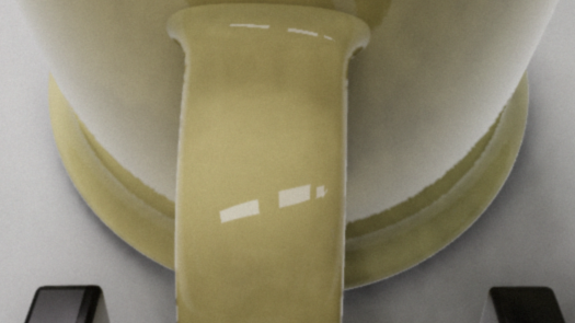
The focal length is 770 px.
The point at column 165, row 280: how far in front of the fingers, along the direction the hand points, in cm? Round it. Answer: 3 cm
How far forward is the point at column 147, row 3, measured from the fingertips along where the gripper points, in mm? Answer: 7 mm
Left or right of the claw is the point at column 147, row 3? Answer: left
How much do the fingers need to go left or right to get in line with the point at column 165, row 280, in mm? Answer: 23 mm to the left
